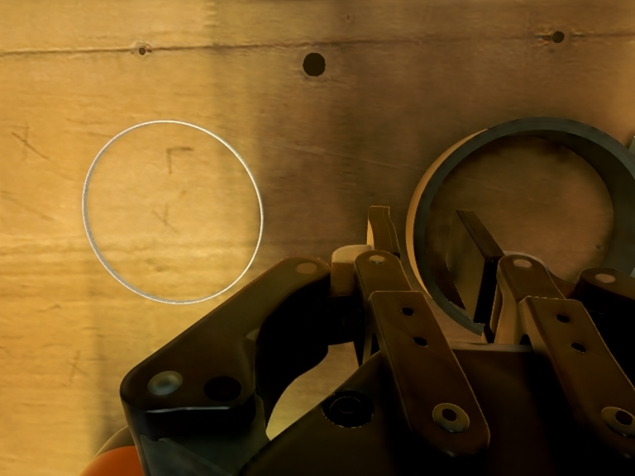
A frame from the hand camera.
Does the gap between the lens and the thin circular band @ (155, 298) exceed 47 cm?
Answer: no
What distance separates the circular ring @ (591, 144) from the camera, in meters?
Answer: The depth is 0.162 m.
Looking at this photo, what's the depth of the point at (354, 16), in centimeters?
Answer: Around 18.1 cm.
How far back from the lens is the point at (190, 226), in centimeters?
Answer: Approximately 20.5 cm.
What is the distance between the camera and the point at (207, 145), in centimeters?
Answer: It's 19.7 cm away.
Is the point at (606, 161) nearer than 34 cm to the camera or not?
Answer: yes
